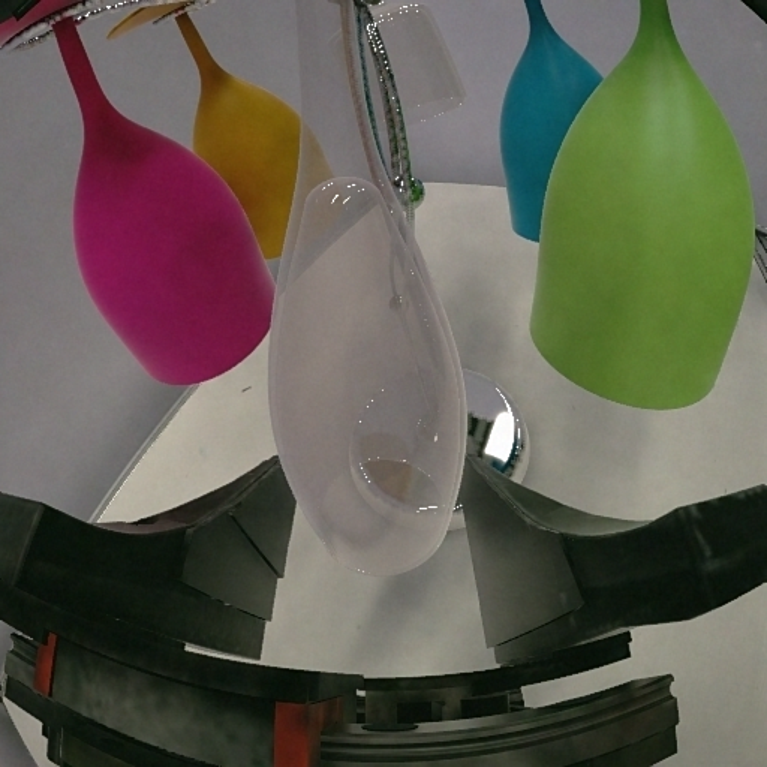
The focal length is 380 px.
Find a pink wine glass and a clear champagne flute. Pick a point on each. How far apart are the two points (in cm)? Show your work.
Pink wine glass: at (143, 210), depth ≈ 9.9 cm
Clear champagne flute: at (379, 430), depth ≈ 7.1 cm
Difference in the image plane ≈ 10.3 cm
Depth difference = 9.9 - 7.1 = 2.8 cm
Distance = sqrt(difference in the image plane^2 + depth difference^2) = sqrt(10.3^2 + 2.8^2) = 10.7 cm
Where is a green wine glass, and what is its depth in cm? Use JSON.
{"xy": [676, 173], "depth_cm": 6.4}
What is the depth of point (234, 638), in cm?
8.3
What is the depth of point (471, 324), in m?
0.40
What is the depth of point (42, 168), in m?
0.21
